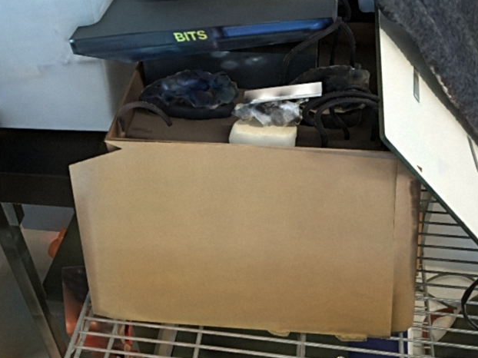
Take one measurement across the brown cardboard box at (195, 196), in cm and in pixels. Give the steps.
Real size ≈ 37.9 cm
Opposite edges: (72, 184), (419, 220)
Size in pixels = √((419 − 72)² + (220 − 184)²) = 349 px
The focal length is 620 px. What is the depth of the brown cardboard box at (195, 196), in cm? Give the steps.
Depth = focal length × real size ÷ size in pixels = 620 × 37.9 ÷ 349 = 67.3 cm
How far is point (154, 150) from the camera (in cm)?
68.6
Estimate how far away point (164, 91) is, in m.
0.74
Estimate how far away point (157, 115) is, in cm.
77.2
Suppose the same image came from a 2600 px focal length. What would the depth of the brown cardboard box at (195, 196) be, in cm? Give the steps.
Depth = focal length × real size ÷ size in pixels = 2600 × 37.9 ÷ 349 = 282.3 cm
